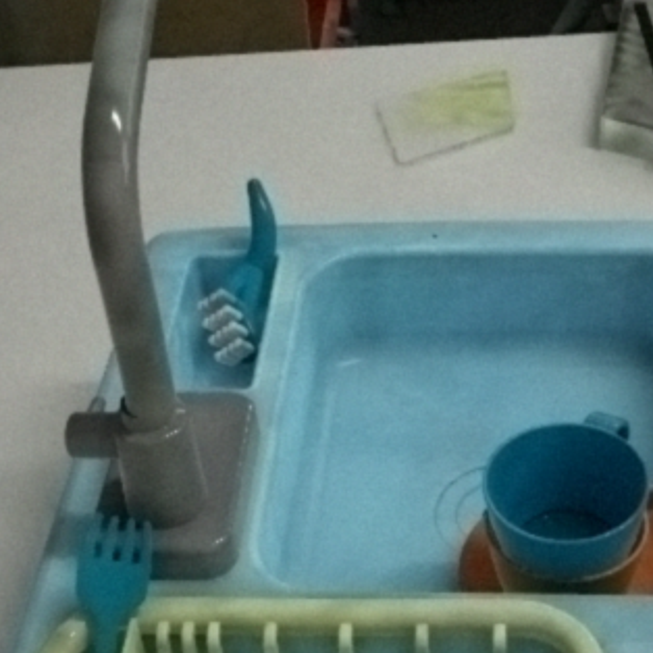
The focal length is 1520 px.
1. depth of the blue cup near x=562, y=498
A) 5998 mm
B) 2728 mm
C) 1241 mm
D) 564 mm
D
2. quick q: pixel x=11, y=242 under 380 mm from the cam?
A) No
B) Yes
A
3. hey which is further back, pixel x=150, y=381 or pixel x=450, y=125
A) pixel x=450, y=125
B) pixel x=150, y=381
A
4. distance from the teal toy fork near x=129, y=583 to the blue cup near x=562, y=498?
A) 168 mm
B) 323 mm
A
